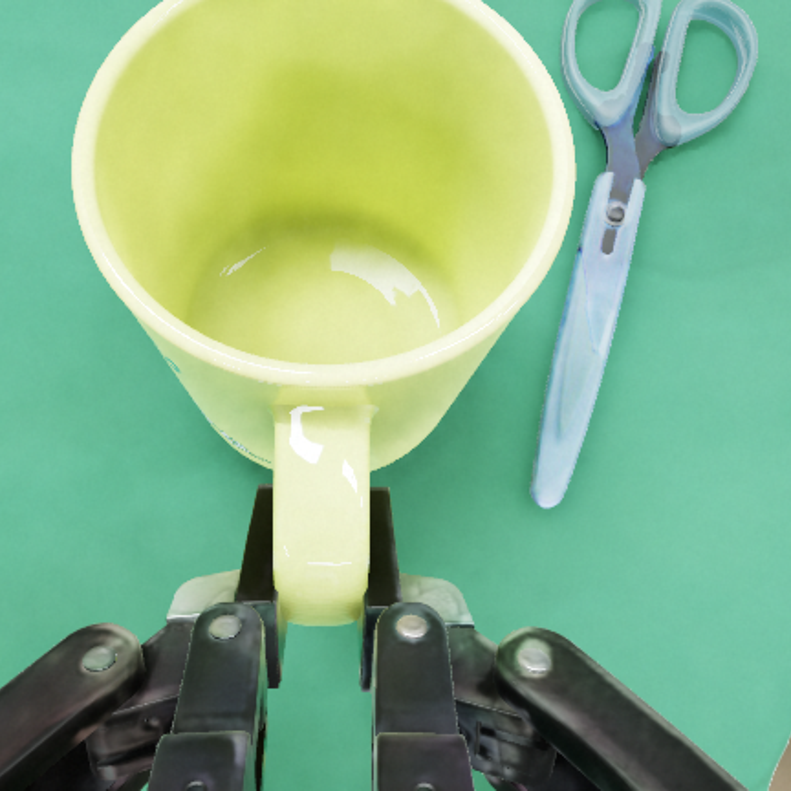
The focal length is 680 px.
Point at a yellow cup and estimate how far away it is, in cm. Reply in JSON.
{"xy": [436, 200], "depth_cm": 18.0}
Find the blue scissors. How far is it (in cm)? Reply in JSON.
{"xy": [614, 110], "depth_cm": 22.5}
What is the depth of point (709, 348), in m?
0.218
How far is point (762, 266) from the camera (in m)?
0.223
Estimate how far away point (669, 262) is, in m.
0.223
